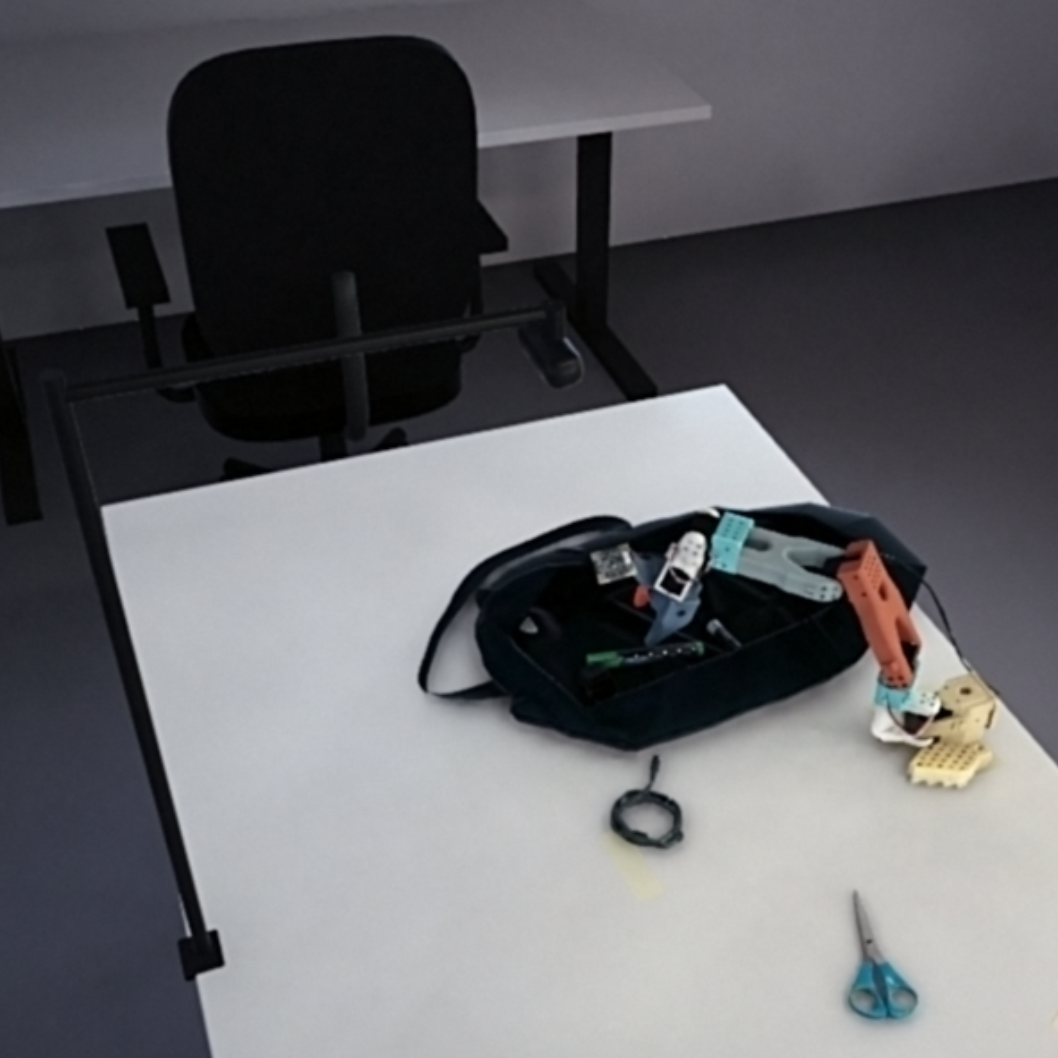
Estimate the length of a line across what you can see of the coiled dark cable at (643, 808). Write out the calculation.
Physical size ~ 6.5 cm
Opposite edges: (610, 822), (671, 798)
Apparent size = sqrt((671 - 610)**2 + (822 - 798)**2) = 66 px
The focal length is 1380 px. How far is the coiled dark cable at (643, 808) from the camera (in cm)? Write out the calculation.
Depth = focal length * physical size / apparent size = 1380 * 6.5 / 66 = 135.9 cm
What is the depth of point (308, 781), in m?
1.36
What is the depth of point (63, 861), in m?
2.20
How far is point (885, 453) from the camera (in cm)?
318.5
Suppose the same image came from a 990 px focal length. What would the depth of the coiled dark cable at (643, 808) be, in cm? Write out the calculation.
Depth = focal length * physical size / apparent size = 990 * 6.5 / 66 = 97.5 cm
